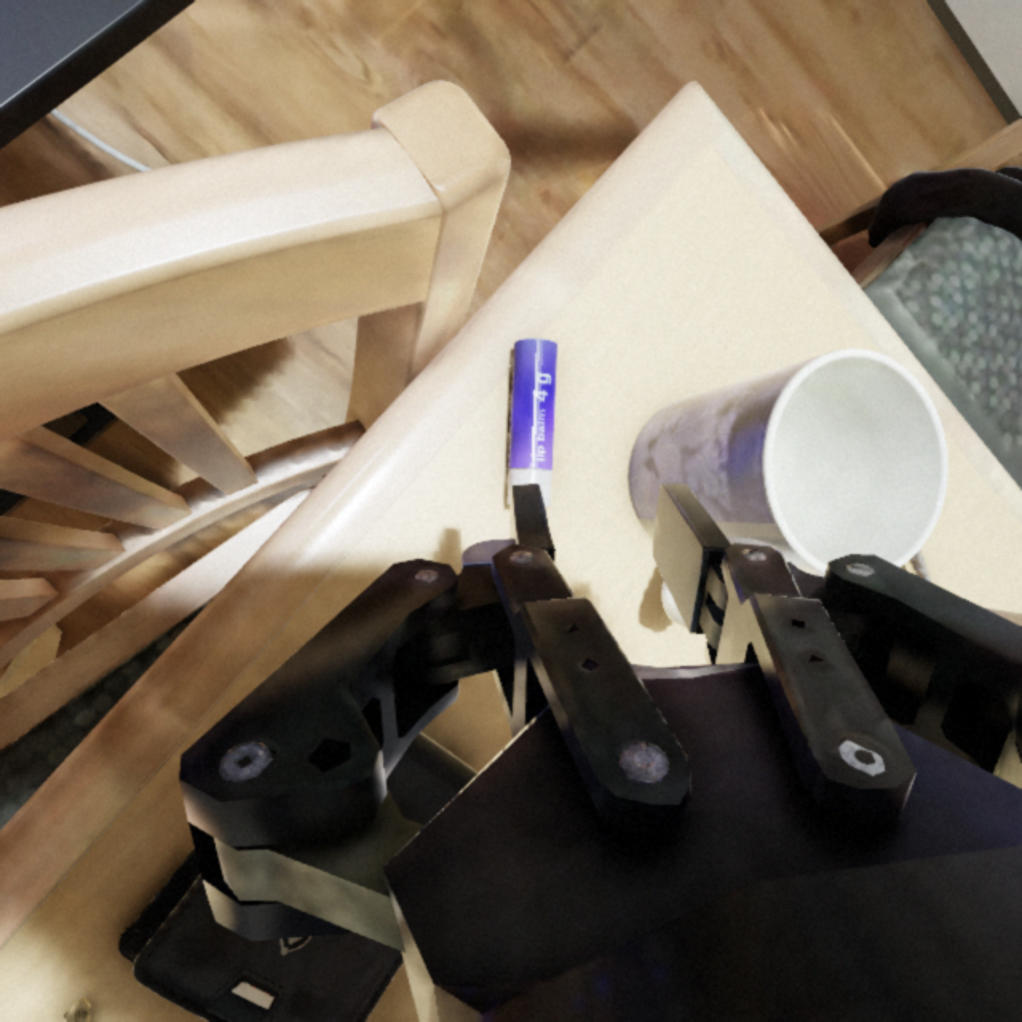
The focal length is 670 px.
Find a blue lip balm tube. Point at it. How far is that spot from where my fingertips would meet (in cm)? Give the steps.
Where the fingertips would meet: pixel (595, 518), depth ≈ 17.6 cm
Blue lip balm tube: pixel (534, 409), depth ≈ 26.5 cm
Forward = object depth − fingertip depth = 26.5 − 17.6 = 8.9 cm
Right of the fingertips ≈ -1.3 cm
Down from the fingertips ≈ -4.2 cm
Total distance = √(forward² + right² + down²) = √(8.9² + (-1.3)² + (-4.2)²) = 9.9 cm
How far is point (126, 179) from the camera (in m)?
0.148
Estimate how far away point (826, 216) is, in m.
1.306
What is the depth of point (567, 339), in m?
0.289
